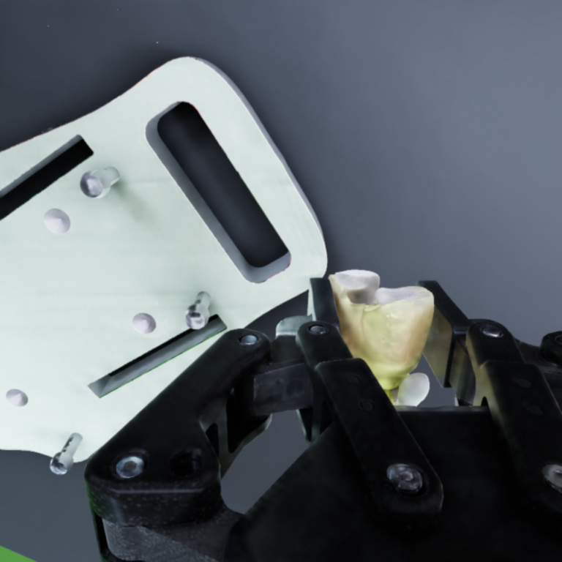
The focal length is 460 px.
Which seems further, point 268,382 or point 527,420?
point 268,382

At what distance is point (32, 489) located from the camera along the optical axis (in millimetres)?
343

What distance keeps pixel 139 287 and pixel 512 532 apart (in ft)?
0.696

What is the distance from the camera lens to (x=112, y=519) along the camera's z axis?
8.0cm

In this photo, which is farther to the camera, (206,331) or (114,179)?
(206,331)

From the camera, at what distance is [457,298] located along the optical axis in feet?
0.892

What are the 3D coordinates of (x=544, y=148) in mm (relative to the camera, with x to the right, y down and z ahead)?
(135, -68, 236)

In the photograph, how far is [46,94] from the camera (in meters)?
0.229

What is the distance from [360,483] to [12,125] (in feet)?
0.804

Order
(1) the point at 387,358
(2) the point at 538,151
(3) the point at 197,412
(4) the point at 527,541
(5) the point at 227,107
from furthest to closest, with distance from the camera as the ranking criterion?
(2) the point at 538,151 > (5) the point at 227,107 > (1) the point at 387,358 > (3) the point at 197,412 > (4) the point at 527,541

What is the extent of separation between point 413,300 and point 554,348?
0.130 ft

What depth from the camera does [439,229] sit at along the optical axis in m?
0.254

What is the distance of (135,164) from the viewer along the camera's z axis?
0.221 m

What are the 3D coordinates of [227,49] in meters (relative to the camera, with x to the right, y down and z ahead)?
(-0.025, -0.110, 0.219)

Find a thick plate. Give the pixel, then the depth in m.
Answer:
[124,250], 0.239 m

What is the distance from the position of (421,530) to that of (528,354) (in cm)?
7.5

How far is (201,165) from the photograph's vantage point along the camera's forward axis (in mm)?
242

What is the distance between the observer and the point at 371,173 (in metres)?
0.242
